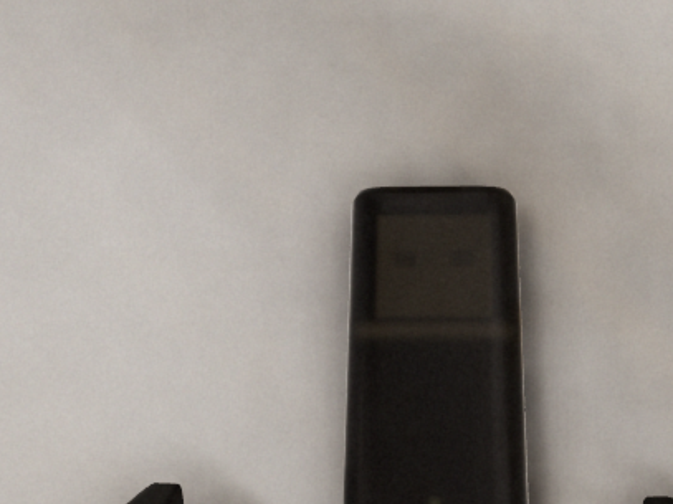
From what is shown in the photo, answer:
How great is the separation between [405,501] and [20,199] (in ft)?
0.194

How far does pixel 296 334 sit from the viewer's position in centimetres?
13.1

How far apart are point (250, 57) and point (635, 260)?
2.08 inches

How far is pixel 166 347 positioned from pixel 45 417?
1.5 cm

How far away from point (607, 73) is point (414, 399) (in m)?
0.050

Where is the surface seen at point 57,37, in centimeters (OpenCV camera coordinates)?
(-3.5, -2.7, 14.8)

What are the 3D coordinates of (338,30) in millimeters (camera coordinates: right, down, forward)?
(0, -28, 146)

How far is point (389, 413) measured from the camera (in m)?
0.117

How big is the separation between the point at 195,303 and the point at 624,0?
6.5cm

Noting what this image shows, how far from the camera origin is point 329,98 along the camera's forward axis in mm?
142

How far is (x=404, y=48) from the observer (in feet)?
0.474

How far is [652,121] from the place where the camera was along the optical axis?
0.138m

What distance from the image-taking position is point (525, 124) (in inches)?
5.49

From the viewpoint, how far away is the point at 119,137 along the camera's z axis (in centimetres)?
14.2

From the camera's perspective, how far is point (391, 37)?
0.477ft

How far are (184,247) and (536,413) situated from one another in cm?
4.4

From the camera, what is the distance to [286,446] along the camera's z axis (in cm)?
12.6

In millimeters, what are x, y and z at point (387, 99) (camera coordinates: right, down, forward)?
(6, -18, 142)
